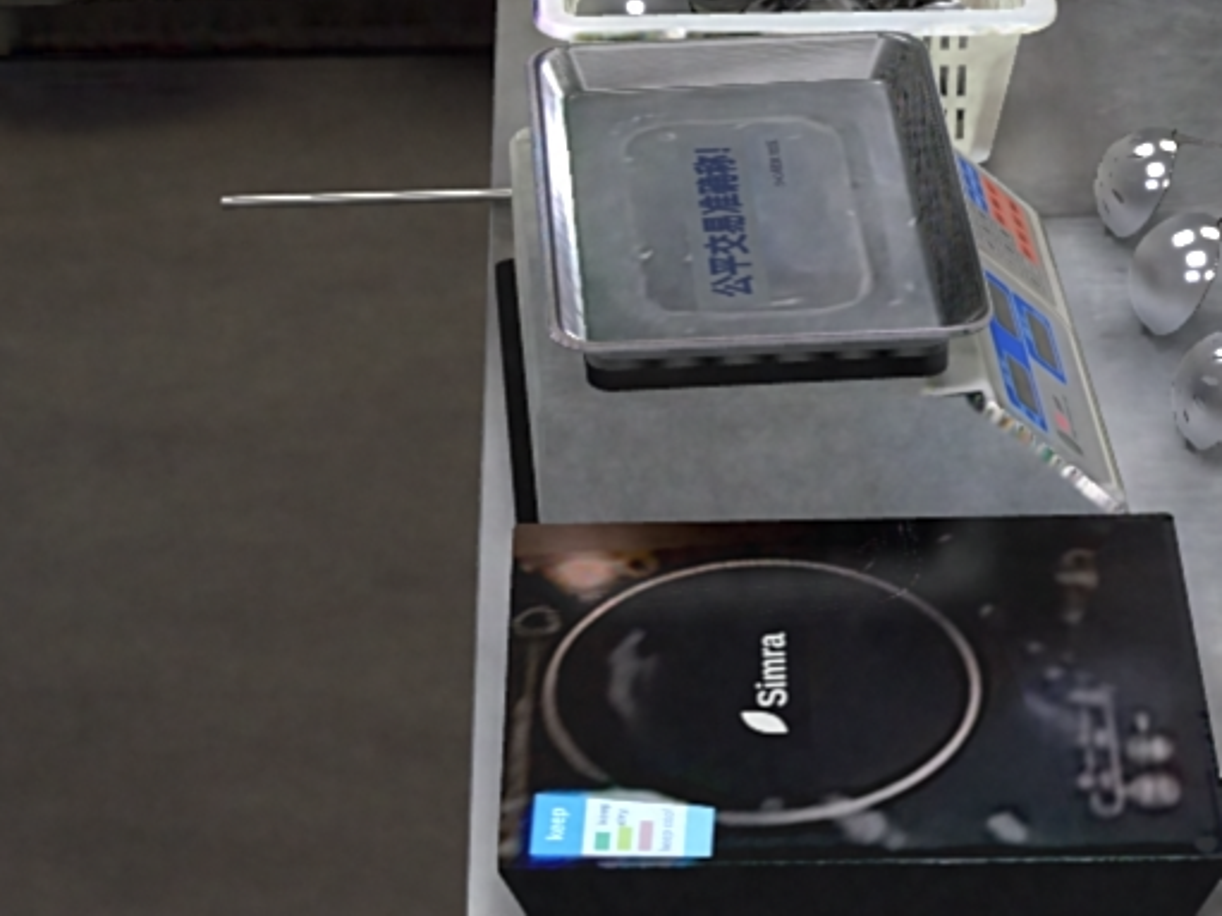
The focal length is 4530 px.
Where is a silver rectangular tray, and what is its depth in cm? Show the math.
Position in the image: (670, 194)
Opposite edges: (536, 204), (963, 185)
Size in the image = √((963 - 536)² + (204 - 185)²) = 427 px
Real size ≈ 23.8 cm
Depth = focal length × real size / size in the image = 4530 × 23.8 / 427 = 252.5 cm
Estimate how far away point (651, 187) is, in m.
2.576
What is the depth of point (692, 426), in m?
2.417
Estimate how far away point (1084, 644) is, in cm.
227.8
